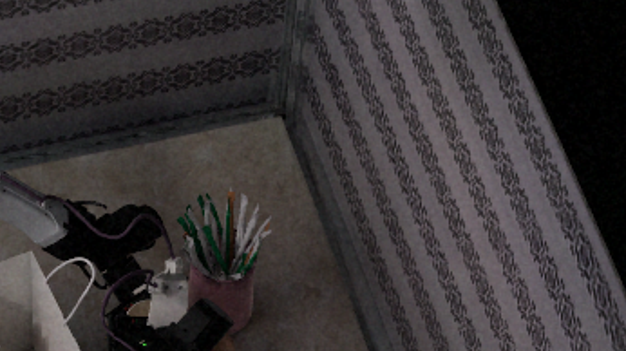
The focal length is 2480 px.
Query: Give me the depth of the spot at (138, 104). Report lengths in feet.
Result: 13.8
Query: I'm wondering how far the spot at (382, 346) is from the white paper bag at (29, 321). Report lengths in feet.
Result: 1.9
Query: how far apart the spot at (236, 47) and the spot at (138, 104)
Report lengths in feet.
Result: 0.6
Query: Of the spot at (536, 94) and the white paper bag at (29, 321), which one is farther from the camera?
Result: white paper bag at (29, 321)
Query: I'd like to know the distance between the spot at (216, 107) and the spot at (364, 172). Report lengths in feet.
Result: 1.4
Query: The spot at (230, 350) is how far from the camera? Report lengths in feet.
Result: 12.5
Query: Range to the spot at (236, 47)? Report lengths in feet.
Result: 13.6
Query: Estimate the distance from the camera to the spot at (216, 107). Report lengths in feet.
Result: 14.0
